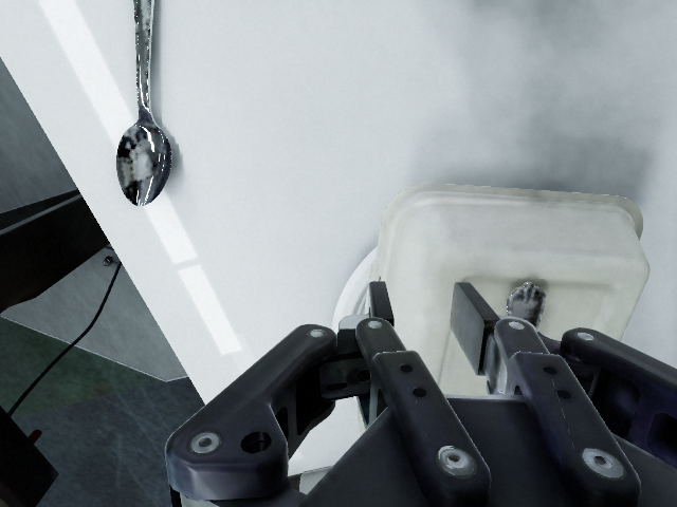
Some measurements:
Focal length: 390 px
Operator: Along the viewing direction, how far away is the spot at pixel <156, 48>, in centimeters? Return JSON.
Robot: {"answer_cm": 24.0}
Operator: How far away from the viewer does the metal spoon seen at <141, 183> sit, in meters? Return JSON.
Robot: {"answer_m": 0.265}
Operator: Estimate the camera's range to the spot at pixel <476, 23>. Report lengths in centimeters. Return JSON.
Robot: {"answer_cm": 23.3}
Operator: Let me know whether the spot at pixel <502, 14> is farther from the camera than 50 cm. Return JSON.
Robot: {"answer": false}
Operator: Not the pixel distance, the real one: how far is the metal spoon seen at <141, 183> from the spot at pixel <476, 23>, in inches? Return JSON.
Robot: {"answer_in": 9.3}
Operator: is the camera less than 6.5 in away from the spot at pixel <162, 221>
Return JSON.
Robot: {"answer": false}
